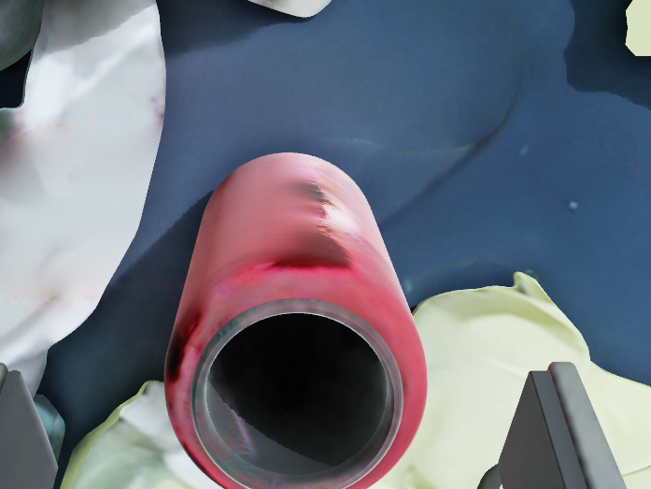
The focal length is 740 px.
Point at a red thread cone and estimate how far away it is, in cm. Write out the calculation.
Location: (315, 286)
Edge pixels: (174, 320), (414, 320)
Apparent span = 414 - 174 = 240 px
True span ~ 4.0 cm
Distance = focal length * true span / apparent span = 740 * 4.0 / 240 = 12.3 cm
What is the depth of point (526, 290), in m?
0.239
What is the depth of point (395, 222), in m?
0.254
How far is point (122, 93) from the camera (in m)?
0.202
